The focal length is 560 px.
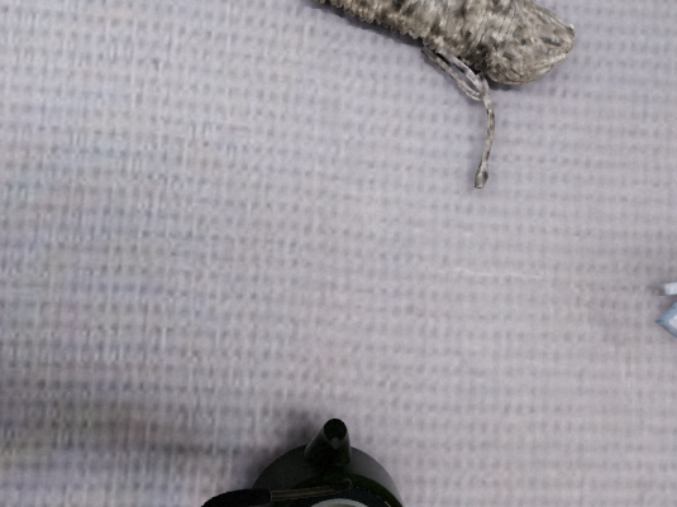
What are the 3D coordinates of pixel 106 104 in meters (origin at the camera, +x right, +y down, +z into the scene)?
(-0.143, -0.090, 0.339)

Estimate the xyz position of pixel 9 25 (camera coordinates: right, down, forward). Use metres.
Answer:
(-0.200, -0.137, 0.335)

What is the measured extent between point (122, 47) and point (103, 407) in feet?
0.72

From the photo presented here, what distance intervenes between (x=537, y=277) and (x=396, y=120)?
13.7 cm

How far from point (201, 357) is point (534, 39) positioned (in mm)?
277

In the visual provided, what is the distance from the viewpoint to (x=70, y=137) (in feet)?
1.09

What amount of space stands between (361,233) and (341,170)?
0.04 metres

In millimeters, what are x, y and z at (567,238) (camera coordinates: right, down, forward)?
(150, -8, 382)

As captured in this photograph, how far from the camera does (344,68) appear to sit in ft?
1.22

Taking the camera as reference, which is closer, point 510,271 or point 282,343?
point 282,343

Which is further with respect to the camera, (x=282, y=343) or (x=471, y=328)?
(x=471, y=328)

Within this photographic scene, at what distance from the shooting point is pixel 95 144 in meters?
0.33

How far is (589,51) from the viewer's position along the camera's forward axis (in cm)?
40.4

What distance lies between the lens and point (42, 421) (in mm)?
305

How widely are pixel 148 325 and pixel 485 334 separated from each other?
211mm

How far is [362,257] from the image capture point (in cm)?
35.4

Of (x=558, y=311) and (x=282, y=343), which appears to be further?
(x=558, y=311)

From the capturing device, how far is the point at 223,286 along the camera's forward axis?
0.34 m

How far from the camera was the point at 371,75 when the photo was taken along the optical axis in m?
0.37

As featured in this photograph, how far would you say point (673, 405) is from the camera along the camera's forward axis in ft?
1.24

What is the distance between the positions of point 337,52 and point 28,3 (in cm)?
19.2
